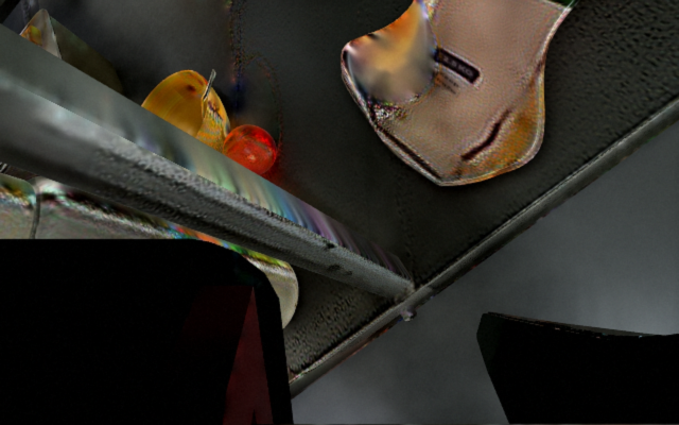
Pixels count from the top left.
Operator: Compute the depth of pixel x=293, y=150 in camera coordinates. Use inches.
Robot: ~15.7 inches
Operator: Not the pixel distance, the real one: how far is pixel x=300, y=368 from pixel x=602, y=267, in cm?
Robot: ~22.1 centimeters
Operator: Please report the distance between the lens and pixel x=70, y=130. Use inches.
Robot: ~4.1 inches
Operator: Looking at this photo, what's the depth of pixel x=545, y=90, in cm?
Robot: ~29.5 centimeters
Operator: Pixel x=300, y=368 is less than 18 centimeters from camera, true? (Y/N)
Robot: N
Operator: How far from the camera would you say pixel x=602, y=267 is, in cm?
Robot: ~26.2 centimeters
